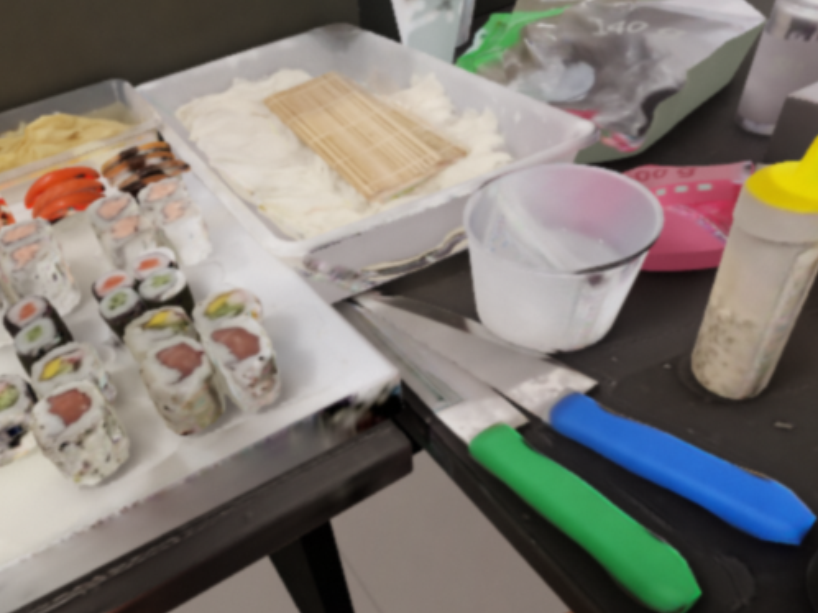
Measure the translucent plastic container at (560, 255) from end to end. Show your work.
True size ≈ 14.1 cm
Edges: (563, 164), (563, 351)
Apparent size = 351 − 164 = 187 px
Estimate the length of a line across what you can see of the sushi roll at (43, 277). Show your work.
True size ≈ 4.0 cm
Edges: (14, 292), (67, 266)
Apparent size = √((67 − 14)² + (292 − 266)²) = 59 px
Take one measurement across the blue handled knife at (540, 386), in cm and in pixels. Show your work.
True size ≈ 32.9 cm
Edges: (364, 291), (807, 532)
Apparent size = √((807 − 364)² + (532 − 291)²) = 504 px
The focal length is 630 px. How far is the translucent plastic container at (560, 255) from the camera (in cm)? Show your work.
Depth = focal length × true size / apparent size = 630 × 14.1 / 187 = 47.5 cm
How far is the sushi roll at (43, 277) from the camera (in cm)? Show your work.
Depth = focal length × true size / apparent size = 630 × 4.0 / 59 = 42.7 cm
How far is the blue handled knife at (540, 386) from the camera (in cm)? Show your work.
Depth = focal length × true size / apparent size = 630 × 32.9 / 504 = 41.1 cm
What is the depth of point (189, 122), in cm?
68.7
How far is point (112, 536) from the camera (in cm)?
34.2
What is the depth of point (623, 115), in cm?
57.5
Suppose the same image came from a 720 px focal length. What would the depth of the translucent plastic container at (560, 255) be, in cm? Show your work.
Depth = focal length × true size / apparent size = 720 × 14.1 / 187 = 54.3 cm
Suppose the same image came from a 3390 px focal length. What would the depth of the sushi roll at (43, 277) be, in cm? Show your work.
Depth = focal length × true size / apparent size = 3390 × 4.0 / 59 = 229.8 cm
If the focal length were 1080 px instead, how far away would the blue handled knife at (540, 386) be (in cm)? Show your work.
Depth = focal length × true size / apparent size = 1080 × 32.9 / 504 = 70.5 cm
